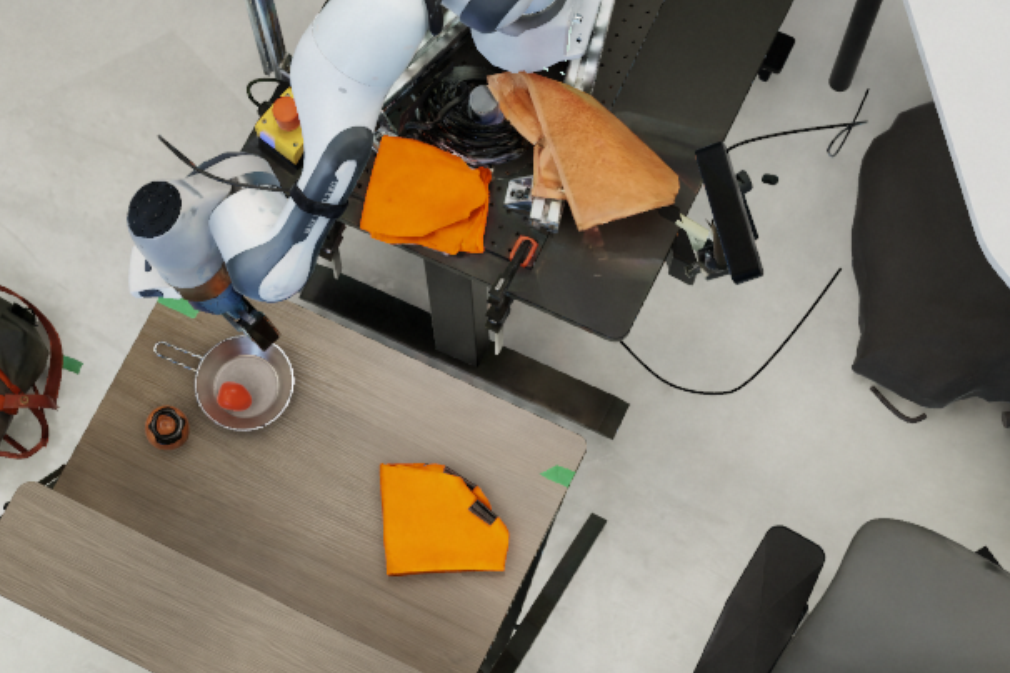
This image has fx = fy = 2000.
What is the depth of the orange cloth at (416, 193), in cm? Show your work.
Physical size ≈ 16.7 cm
Edge pixels: (368, 185), (488, 206)
Apparent size = sqrt((488 - 368)^2 + (206 - 185)^2) = 122 px
Distance from the camera = focal length * physical size / apparent size = 2000 * 16.7 / 122 = 273.8 cm
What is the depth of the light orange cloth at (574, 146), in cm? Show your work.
Physical size ≈ 16.1 cm
Edge pixels: (532, 194), (607, 110)
Apparent size = sqrt((607 - 532)^2 + (194 - 110)^2) = 113 px
Distance from the camera = focal length * physical size / apparent size = 2000 * 16.1 / 113 = 285.0 cm
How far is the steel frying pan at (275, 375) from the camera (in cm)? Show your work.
Physical size ≈ 12.6 cm
Edge pixels: (221, 340), (229, 429)
Apparent size = sqrt((229 - 221)^2 + (429 - 340)^2) = 89 px
Distance from the camera = focal length * physical size / apparent size = 2000 * 12.6 / 89 = 283.1 cm
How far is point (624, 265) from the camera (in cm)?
272.2
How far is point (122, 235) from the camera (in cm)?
358.6
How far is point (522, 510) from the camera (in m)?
2.681
